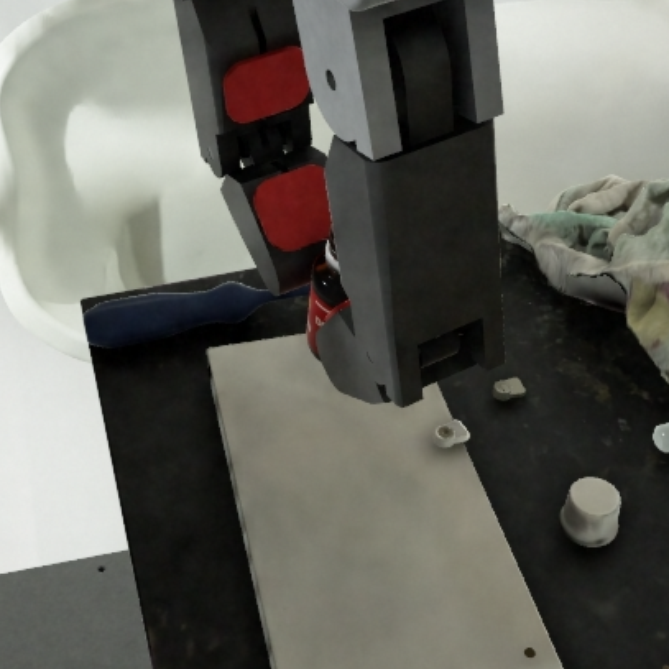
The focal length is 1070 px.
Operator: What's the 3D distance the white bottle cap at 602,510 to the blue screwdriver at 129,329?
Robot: 23.6 cm
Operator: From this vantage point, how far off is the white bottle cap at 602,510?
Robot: 42.7 cm
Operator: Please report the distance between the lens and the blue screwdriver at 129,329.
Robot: 51.5 cm
